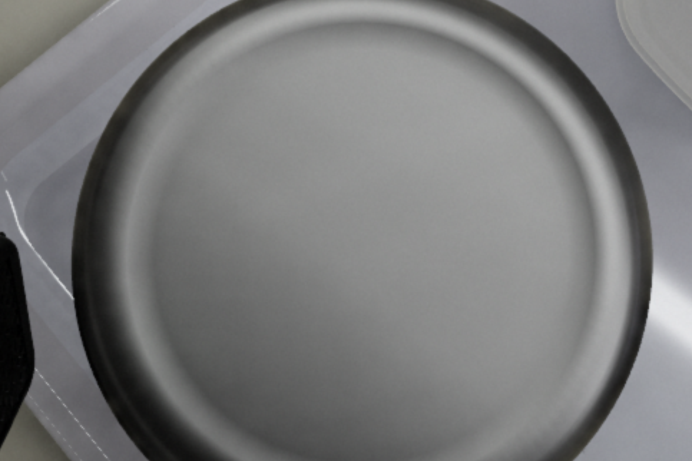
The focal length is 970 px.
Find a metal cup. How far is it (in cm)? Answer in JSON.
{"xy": [473, 252], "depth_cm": 10.0}
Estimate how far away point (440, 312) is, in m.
0.100
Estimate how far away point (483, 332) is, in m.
0.099
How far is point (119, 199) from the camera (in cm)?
10.0
